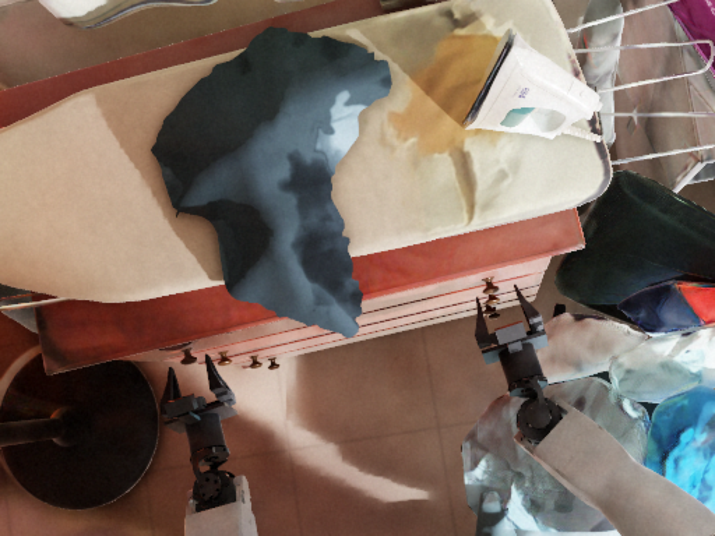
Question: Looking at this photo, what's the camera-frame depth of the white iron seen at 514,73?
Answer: 3.9 feet

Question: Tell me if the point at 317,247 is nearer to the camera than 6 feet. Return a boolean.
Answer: true

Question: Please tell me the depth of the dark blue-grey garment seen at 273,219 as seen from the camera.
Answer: 4.4 feet

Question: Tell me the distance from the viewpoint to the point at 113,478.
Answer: 8.3 feet

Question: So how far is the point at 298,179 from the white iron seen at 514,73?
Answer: 1.1 feet

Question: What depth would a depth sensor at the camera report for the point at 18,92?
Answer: 5.1 feet

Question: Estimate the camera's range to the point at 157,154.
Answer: 4.7 feet

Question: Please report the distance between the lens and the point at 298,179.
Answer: 4.5 feet

